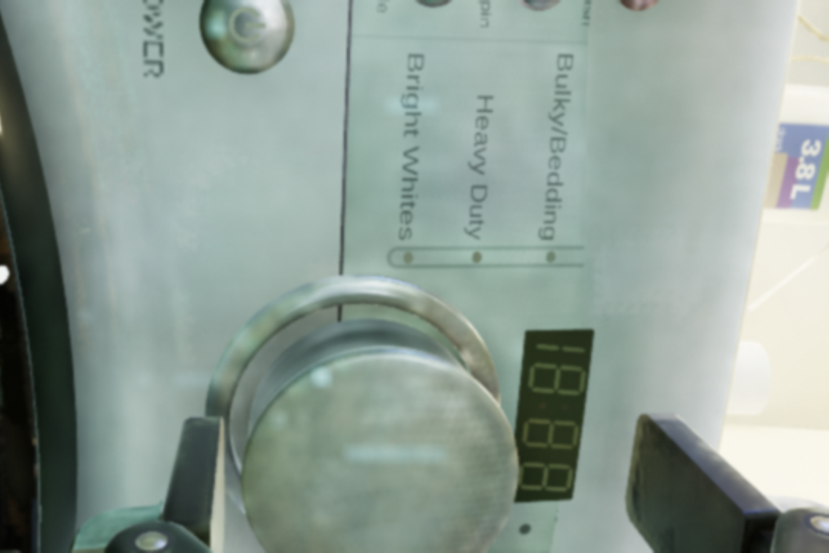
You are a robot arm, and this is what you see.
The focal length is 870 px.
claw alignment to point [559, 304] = 3 centimetres right / 2 centimetres up
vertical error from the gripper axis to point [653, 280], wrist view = 3 centimetres up
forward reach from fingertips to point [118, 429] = 1 centimetre
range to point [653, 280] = 18 centimetres
